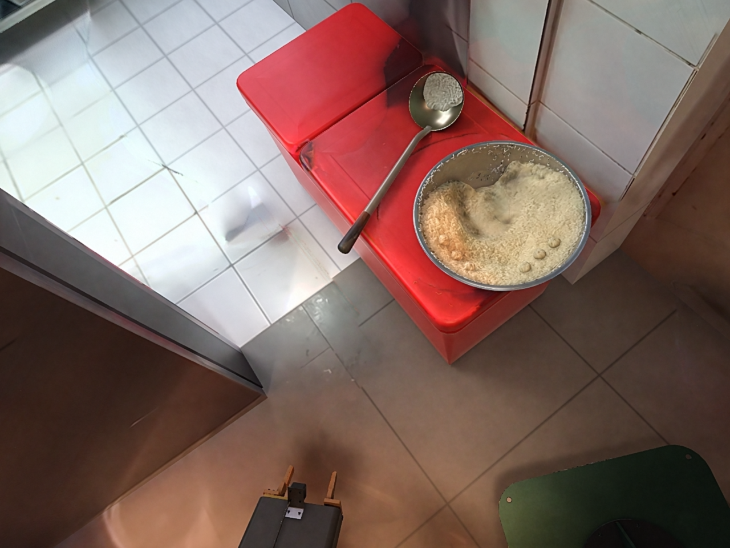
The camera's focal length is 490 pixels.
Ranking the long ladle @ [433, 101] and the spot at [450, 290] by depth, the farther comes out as the long ladle @ [433, 101].
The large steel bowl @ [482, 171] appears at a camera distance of 113.7 cm.
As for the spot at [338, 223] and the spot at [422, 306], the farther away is the spot at [338, 223].
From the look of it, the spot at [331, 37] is 147.0 cm from the camera.
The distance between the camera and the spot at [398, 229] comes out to 117.0 cm.
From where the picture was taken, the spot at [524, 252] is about 103.5 cm away.
